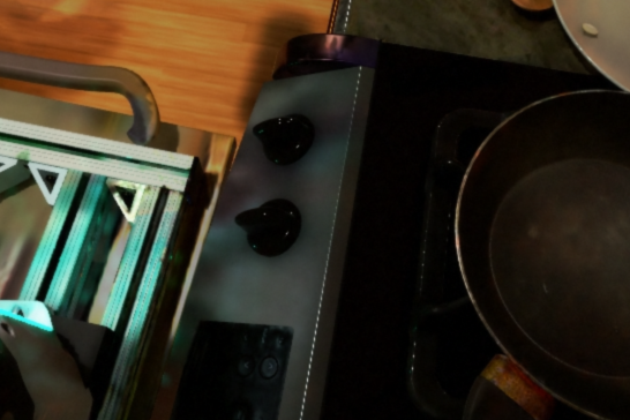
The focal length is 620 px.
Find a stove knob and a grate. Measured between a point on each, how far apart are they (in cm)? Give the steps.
Stove knob: at (283, 218), depth ≈ 45.1 cm
Grate: at (424, 394), depth ≈ 38.7 cm
Offset across the image ≈ 14.0 cm
Depth offset = 45.1 − 38.7 = 6.4 cm
Distance = √(offset across the image² + depth offset²) = √(14.0² + 6.4²) = 15.4 cm
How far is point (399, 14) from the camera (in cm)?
53.0
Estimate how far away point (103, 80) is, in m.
0.615
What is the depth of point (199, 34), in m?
1.612
